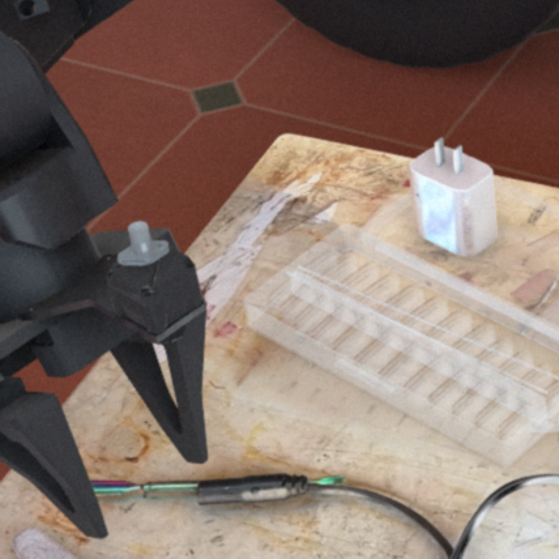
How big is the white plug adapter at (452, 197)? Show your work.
Physical size: about 5.6 cm
Edges: (448, 147), (457, 254)
Size in the image = sqrt((457 - 448)^2 + (254 - 147)^2) = 107 px
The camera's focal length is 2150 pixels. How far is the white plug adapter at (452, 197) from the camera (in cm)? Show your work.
Depth = focal length * physical size / size in the image = 2150 * 5.6 / 107 = 112.5 cm
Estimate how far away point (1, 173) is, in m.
0.870
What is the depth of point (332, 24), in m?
2.474
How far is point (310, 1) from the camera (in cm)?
246.9
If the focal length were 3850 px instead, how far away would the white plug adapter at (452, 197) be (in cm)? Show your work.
Depth = focal length * physical size / size in the image = 3850 * 5.6 / 107 = 201.5 cm
